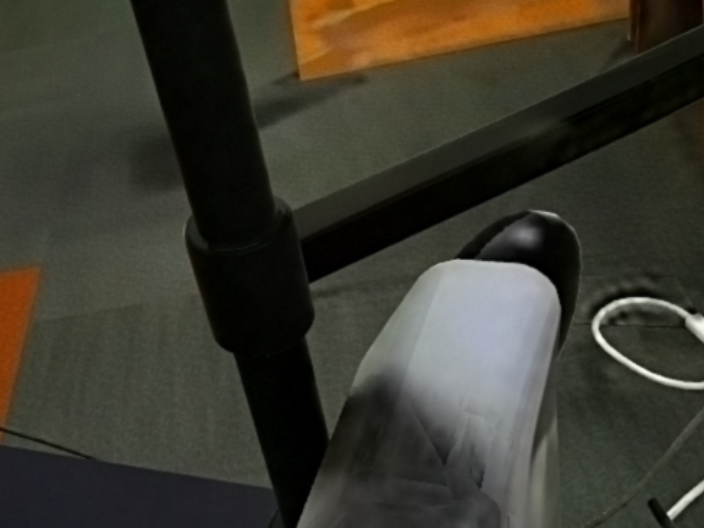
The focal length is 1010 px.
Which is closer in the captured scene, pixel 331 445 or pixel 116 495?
pixel 331 445

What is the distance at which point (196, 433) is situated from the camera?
168.4 centimetres

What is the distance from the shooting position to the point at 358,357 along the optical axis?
1.780 meters

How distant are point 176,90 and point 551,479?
0.200m

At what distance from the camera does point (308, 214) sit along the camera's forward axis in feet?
1.241

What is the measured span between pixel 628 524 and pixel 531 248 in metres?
1.152

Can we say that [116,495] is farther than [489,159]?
Yes

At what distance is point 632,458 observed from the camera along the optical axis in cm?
153.2

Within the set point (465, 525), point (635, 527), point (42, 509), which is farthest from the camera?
point (635, 527)

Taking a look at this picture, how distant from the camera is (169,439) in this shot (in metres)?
1.682

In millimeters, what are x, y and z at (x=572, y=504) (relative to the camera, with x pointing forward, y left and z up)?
(1480, -310, -342)

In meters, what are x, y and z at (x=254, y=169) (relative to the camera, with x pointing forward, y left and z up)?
(0.332, 0.032, 0.031)

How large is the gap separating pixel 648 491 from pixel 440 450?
1.286m

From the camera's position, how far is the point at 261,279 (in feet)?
1.139

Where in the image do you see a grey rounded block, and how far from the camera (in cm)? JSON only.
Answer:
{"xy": [471, 390], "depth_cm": 30.3}

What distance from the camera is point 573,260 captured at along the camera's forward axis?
39.9 cm

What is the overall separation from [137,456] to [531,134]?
1.381 metres

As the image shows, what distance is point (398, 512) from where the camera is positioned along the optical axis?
0.911ft
